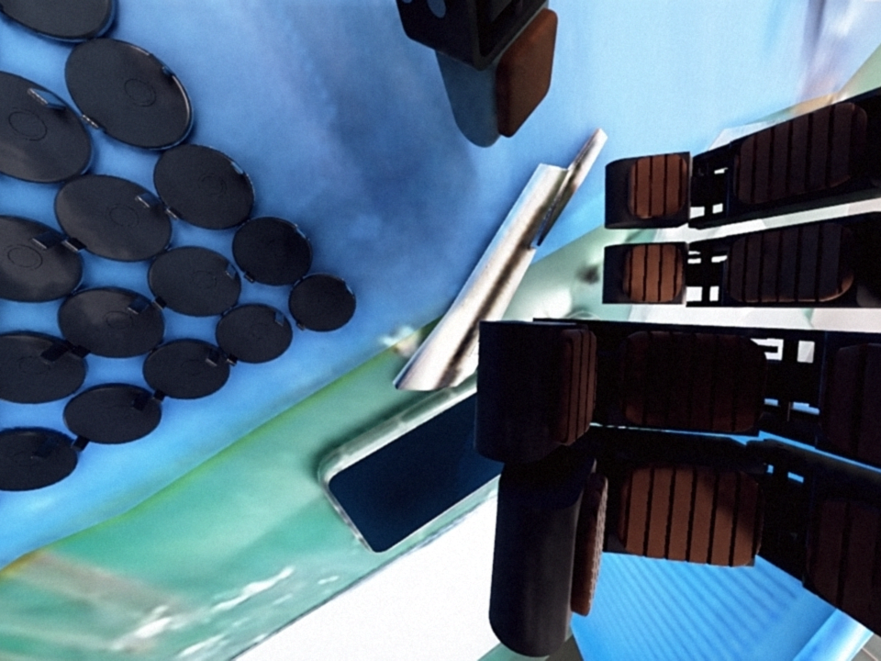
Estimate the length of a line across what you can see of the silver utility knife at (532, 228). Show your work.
Actual size ≈ 13.6 cm
Edge pixels: (424, 390), (600, 128)
Size in pixels = sqrt((600 - 424)^2 + (390 - 128)^2) = 316 px
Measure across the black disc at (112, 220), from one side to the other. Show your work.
Actual size ≈ 2.2 cm
Edge pixels: (104, 258), (122, 177)
Size in pixels = sqrt((122 - 104)^2 + (258 - 177)^2) = 83 px
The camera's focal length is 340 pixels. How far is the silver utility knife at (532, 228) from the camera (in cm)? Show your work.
Depth = focal length * actual size / size in pixels = 340 * 13.6 / 316 = 14.6 cm
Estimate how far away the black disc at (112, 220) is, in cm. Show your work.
Depth = focal length * actual size / size in pixels = 340 * 2.2 / 83 = 9.0 cm
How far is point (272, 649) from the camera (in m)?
0.193
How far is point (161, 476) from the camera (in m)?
0.126
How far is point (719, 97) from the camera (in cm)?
17.4
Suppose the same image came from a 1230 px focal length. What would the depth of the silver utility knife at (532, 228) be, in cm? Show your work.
Depth = focal length * actual size / size in pixels = 1230 * 13.6 / 316 = 52.9 cm
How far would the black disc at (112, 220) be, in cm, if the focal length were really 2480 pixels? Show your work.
Depth = focal length * actual size / size in pixels = 2480 * 2.2 / 83 = 65.7 cm
